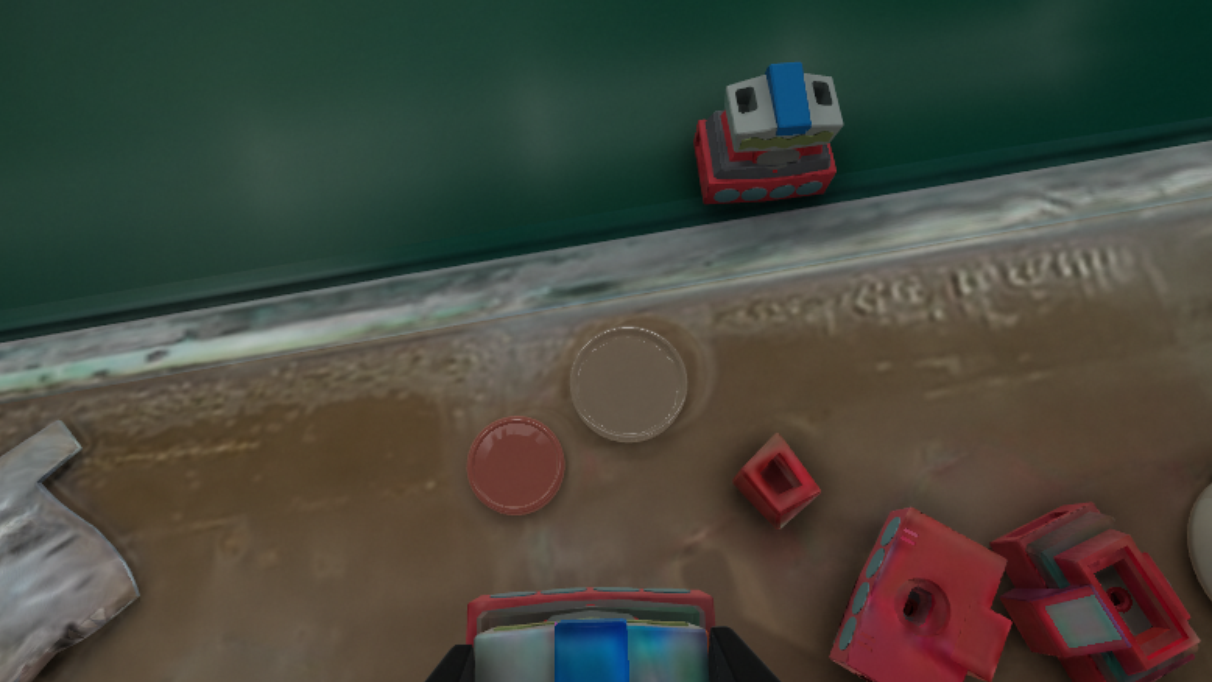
> Is the width of the round cap at x=642, y=368 above 20 mm?
yes
> Which one's further back, the round cap at x=642, y=368 or the red block at x=926, y=580?
the round cap
